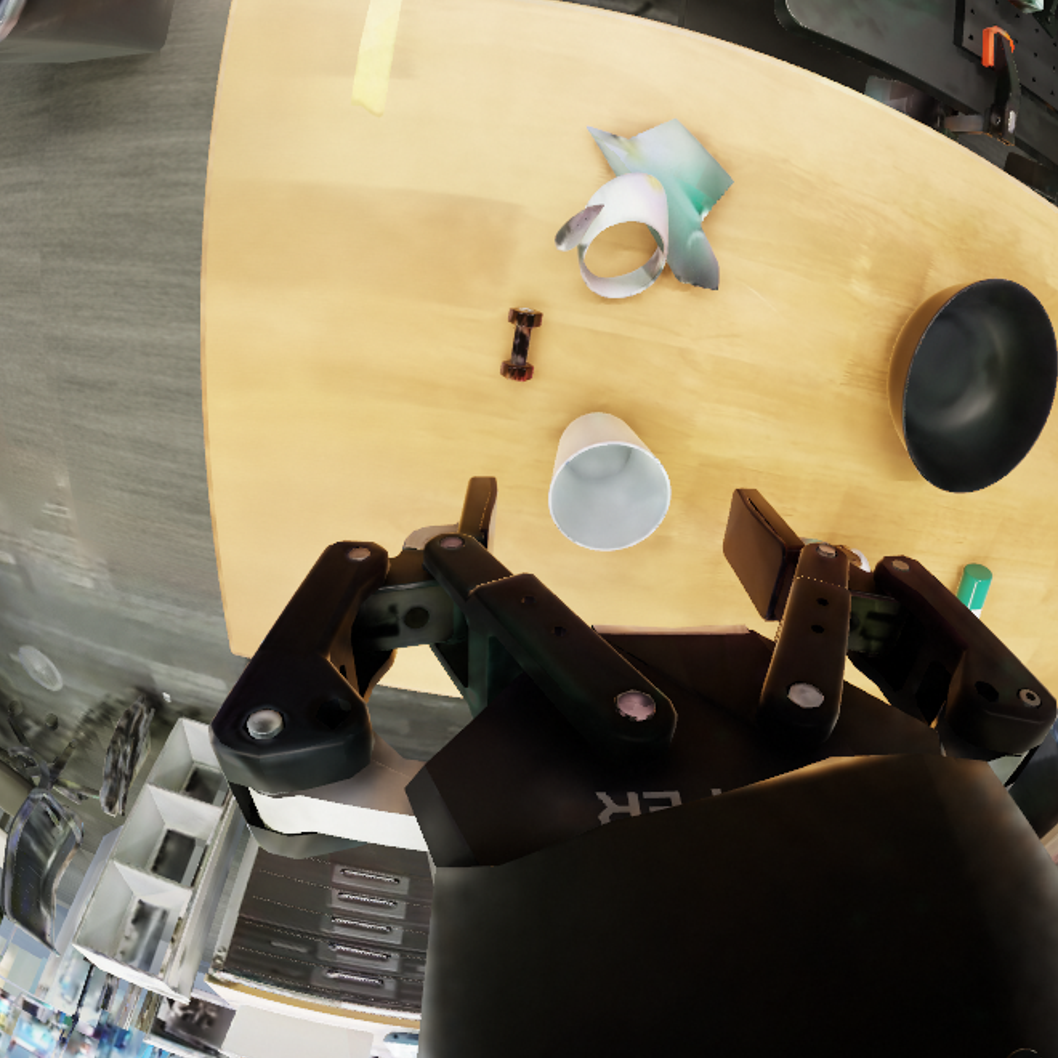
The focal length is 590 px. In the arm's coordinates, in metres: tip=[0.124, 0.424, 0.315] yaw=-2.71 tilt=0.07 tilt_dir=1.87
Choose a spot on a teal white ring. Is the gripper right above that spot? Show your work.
Teal white ring: at (659, 173)
Going straight down, the gripper lands at: (563, 328)
Error right in the picture ≈ 0.053 m
Error up in the picture ≈ 0.111 m
Picture right, in the arm's axes = (cos(yaw), sin(yaw)) = (cos(-2.71), sin(-2.71)) = (-0.908, -0.418)
Picture up, in the arm's axes = (-sin(yaw), cos(yaw)) = (0.418, -0.908)
Move = error right × picture right + error up × picture up = 0.053 × (-0.908, -0.418) + 0.111 × (0.418, -0.908) = (-0.002, -0.123) m
Target = tip + move = (0.124, 0.424) + (-0.002, -0.123) = (0.122, 0.301) m
Length of the move = √((-0.002)² + (-0.123)²) = 0.123 m
Lined up (within 0.02 m)? 0.123 ≥ 0.02, so no
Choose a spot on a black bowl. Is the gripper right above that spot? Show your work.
Black bowl: at (993, 331)
Going straight down, the gripper lands at: (563, 328)
Error right in the picture ≈ 0.362 m
Error up in the picture ≈ 0.048 m
Picture right, in the arm's axes = (cos(yaw), sin(yaw)) = (cos(-2.71), sin(-2.71)) = (-0.908, -0.418)
Picture up, in the arm's axes = (-sin(yaw), cos(yaw)) = (0.418, -0.908)
Move = error right × picture right + error up × picture up = 0.362 × (-0.908, -0.418) + 0.048 × (0.418, -0.908) = (-0.309, -0.195) m
Target = tip + move = (0.124, 0.424) + (-0.309, -0.195) = (-0.185, 0.229) m
Length of the move = √((-0.309)² + (-0.195)²) = 0.365 m
Lined up (within 0.02 m)? 0.365 ≥ 0.02, so no
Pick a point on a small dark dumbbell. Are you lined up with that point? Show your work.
Small dark dumbbell: at (520, 358)
Going straight down, the gripper lands at: (563, 328)
Error right in the picture ≈ -0.030 m
Error up in the picture ≈ -0.019 m
Picture right, in the arm's axes = (cos(yaw), sin(yaw)) = (cos(-2.71), sin(-2.71)) = (-0.908, -0.418)
Picture up, in the arm's axes = (-sin(yaw), cos(yaw)) = (0.418, -0.908)
Move = error right × picture right + error up × picture up = -0.030 × (-0.908, -0.418) + (-0.019) × (0.418, -0.908) = (0.019, 0.030) m
Target = tip + move = (0.124, 0.424) + (0.019, 0.030) = (0.143, 0.454) m
Length of the move = √(0.019² + 0.030²) = 0.036 m
Lined up (within 0.02 m)? 0.036 ≥ 0.02, so no
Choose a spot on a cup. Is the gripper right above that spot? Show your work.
Cup: at (603, 508)
Going straight down, the gripper lands at: (563, 328)
Error right in the picture ≈ 0.035 m
Error up in the picture ≈ -0.118 m
Picture right, in the arm's axes = (cos(yaw), sin(yaw)) = (cos(-2.71), sin(-2.71)) = (-0.908, -0.418)
Picture up, in the arm's axes = (-sin(yaw), cos(yaw)) = (0.418, -0.908)
Move = error right × picture right + error up × picture up = 0.035 × (-0.908, -0.418) + (-0.118) × (0.418, -0.908) = (-0.081, 0.093) m
Target = tip + move = (0.124, 0.424) + (-0.081, 0.093) = (0.043, 0.517) m
Length of the move = √((-0.081)² + 0.093²) = 0.123 m
Lined up (within 0.02 m)? 0.123 ≥ 0.02, so no
